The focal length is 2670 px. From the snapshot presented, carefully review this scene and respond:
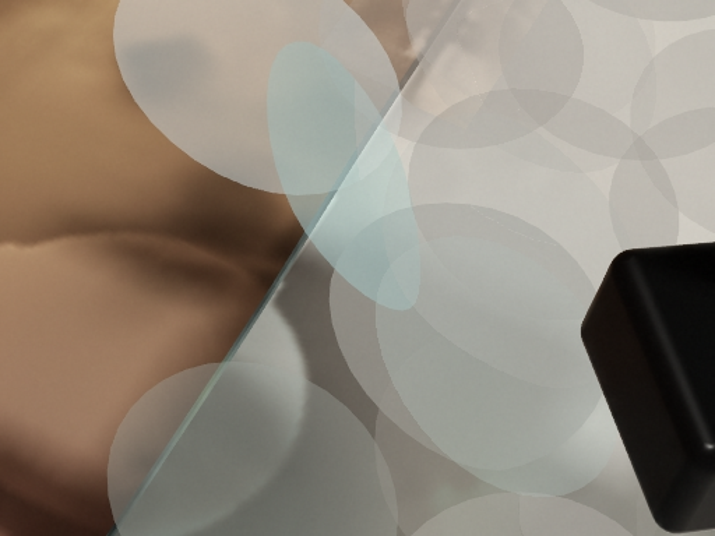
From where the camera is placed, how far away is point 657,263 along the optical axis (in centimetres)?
41.5

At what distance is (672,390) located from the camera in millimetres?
401

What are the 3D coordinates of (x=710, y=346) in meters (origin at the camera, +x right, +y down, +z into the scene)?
(0.054, 0.012, 0.406)

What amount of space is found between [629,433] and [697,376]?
0.018 metres

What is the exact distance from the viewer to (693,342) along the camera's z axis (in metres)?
0.406

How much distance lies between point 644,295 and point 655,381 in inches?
0.57

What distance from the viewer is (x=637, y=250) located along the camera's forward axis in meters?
0.416

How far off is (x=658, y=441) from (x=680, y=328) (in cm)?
1.8

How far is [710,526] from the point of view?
409 millimetres

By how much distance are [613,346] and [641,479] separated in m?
0.021

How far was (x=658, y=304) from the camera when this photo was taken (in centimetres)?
40.9

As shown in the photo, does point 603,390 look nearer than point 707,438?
No

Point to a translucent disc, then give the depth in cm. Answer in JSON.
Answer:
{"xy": [483, 194], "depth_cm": 54.5}

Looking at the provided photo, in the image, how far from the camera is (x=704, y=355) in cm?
40.5

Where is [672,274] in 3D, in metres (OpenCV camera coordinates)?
(0.049, 0.001, 0.414)

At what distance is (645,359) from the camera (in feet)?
1.335
